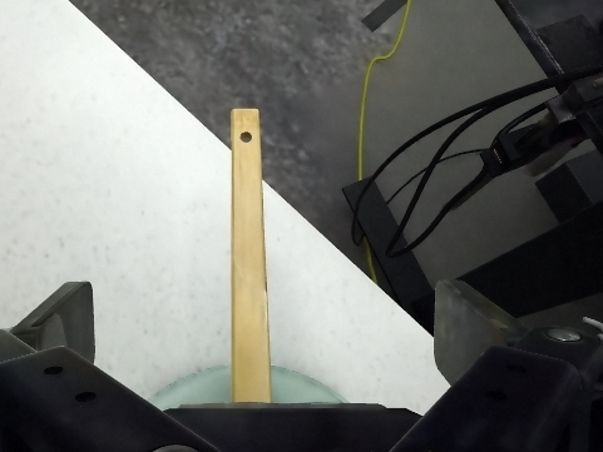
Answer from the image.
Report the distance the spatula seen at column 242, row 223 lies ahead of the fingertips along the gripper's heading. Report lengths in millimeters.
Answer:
Roughly 86 mm.
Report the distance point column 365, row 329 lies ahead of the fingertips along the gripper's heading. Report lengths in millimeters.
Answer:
Roughly 154 mm.
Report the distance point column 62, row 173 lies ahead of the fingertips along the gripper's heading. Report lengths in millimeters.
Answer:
Roughly 195 mm.
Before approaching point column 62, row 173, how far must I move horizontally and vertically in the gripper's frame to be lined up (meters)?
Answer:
Move the gripper 0.109 m to the left and 0.014 m up.
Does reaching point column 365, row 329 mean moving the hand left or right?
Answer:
Right for point column 365, row 329.
